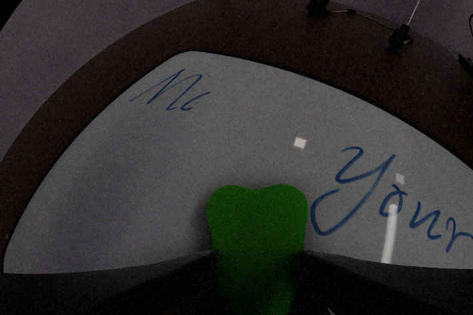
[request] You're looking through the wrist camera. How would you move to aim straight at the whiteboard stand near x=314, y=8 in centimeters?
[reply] 9.6 centimetres right; 28.6 centimetres up
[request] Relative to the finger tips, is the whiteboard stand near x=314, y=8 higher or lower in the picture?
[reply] higher
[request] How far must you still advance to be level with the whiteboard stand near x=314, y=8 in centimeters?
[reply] 22.3 centimetres
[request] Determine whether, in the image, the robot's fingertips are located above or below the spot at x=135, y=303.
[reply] above
